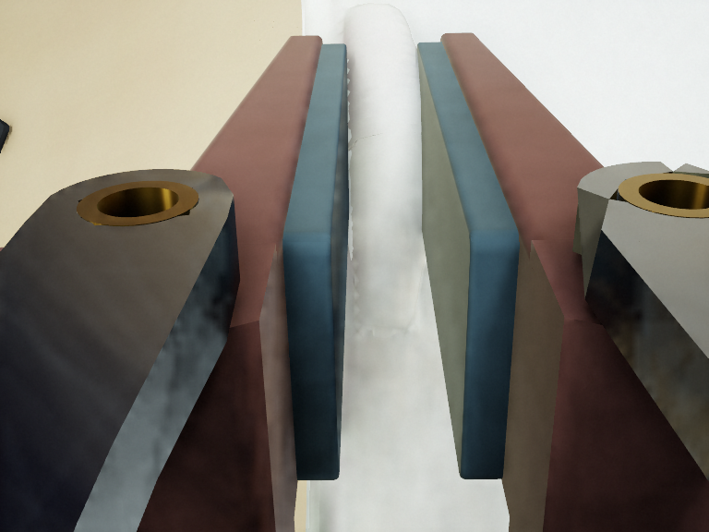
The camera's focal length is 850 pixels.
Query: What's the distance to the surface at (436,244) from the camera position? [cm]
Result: 7.9 cm
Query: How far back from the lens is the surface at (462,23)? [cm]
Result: 12.3 cm
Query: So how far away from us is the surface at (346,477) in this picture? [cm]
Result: 11.6 cm
